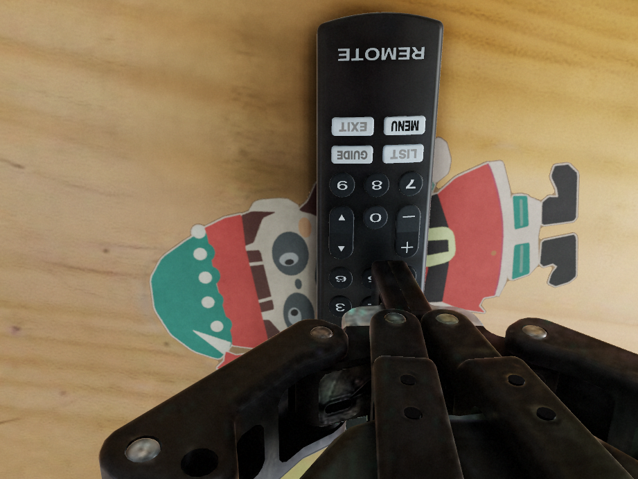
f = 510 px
depth of the point at column 458, row 243 (inches): 7.7
the point at column 188, row 468 camera distance (inches): 3.3
the point at column 16, row 224 distance from the point at column 71, row 35 (inches): 2.7
viewer distance to the point at column 355, row 281 (inches): 7.1
the point at column 446, row 132 distance from lens (inches): 7.1
the point at column 71, row 35 distance from lens (inches): 6.1
3D dist the point at column 188, row 468 to the point at column 446, row 132 (inches): 5.5
